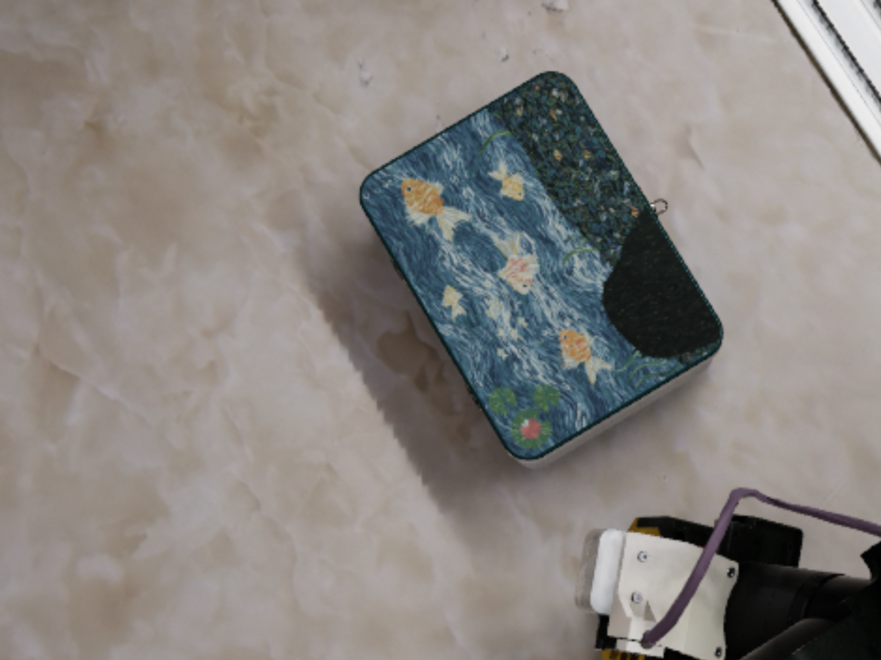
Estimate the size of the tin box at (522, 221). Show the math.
Real span ≈ 17.9 cm
Edge pixels: (461, 118), (635, 412)
Span in the image = sqrt((635 - 461)^2 + (412 - 118)^2) = 342 px
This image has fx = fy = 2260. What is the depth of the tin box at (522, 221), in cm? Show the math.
Depth = focal length * real span / span in the image = 2260 * 17.9 / 342 = 118.3 cm
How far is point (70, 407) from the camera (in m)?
1.243
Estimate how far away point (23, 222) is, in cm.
125.8
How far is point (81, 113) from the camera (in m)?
1.266
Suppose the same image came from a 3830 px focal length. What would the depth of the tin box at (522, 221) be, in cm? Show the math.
Depth = focal length * real span / span in the image = 3830 * 17.9 / 342 = 200.5 cm
